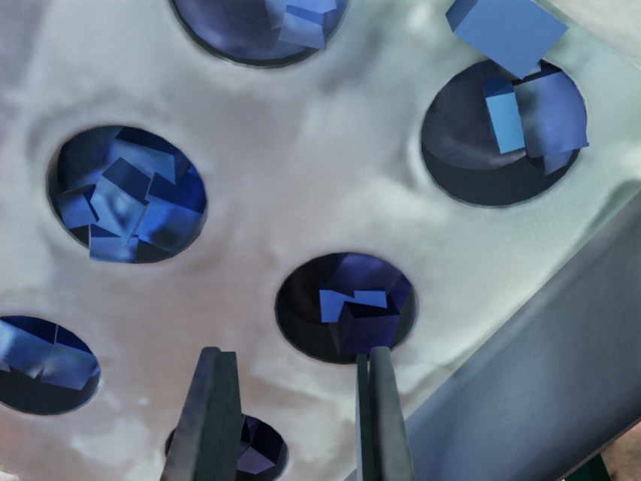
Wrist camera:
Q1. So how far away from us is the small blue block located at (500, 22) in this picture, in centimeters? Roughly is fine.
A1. 12 centimeters

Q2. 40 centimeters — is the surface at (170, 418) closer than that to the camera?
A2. yes

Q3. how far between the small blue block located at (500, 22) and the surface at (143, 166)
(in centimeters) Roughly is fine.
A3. 8 centimeters

